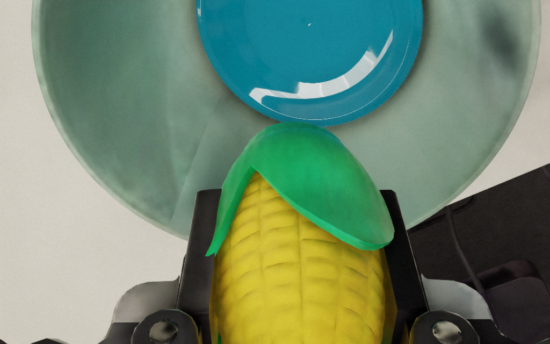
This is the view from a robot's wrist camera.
What's the distance to pixel x=261, y=169 from the camera position?
Answer: About 12.1cm from the camera.
Of pixel x=158, y=280 and pixel x=446, y=210, which lies nearer to the camera?
Answer: Pixel x=158, y=280, by the look of it.
pixel x=472, y=95 or pixel x=64, y=316 nearer to camera
Answer: Pixel x=472, y=95 is in front.
Next, the distance between pixel x=158, y=280 and pixel x=261, y=169.
Answer: Roughly 27.4cm in a straight line.
Where along the depth axis is pixel x=204, y=207, counting from the camera?
Answer: Estimated at 12.4cm.
Checking: how far is pixel x=532, y=342 from my camera right now?
Answer: 49.9cm from the camera.
